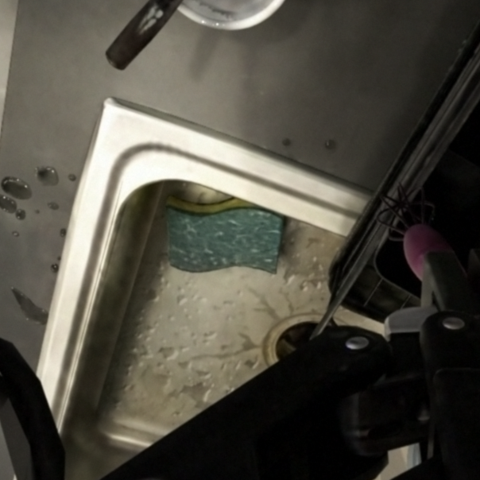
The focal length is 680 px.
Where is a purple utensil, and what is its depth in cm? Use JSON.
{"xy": [422, 240], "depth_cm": 20.4}
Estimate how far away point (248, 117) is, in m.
0.47
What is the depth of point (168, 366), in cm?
79.2
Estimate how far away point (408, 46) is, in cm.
44.5
